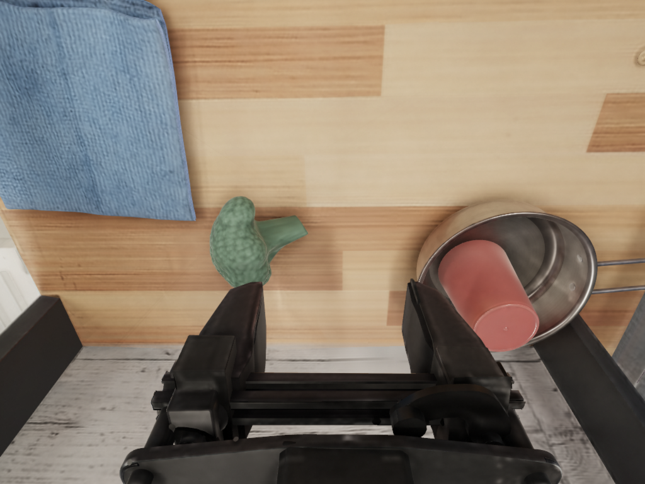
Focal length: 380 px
Between the spot at pixel (433,167) and the spot at pixel (487,33), the object deeper in the scene is the spot at pixel (433,167).
Measured from the camera, the red cup at (475,287) is twenty centimetres away.
The camera sees the green toy broccoli at (257,242) at a depth of nineteen centimetres.
Of the spot at pixel (555,179) and the spot at pixel (17,33), the one sitting further away is the spot at pixel (555,179).
